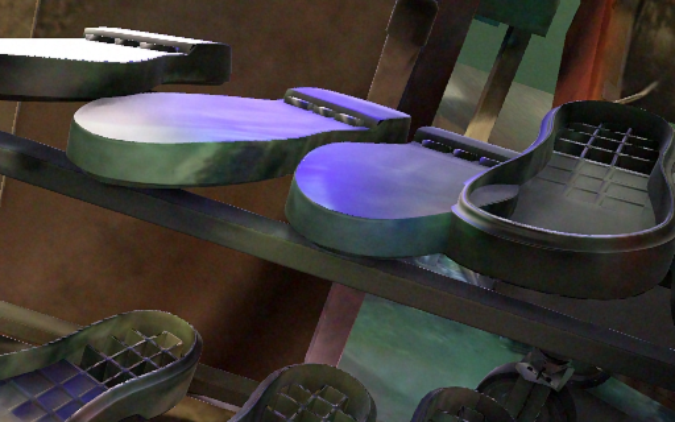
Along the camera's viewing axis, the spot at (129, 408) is 0.531 m out.
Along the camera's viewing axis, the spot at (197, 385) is 0.623 m out.
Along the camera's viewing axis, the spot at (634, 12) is 1.558 m out.
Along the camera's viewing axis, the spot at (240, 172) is 0.408 m out.
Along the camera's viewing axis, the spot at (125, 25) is 0.787 m out.
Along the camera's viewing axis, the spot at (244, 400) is 0.625 m out.
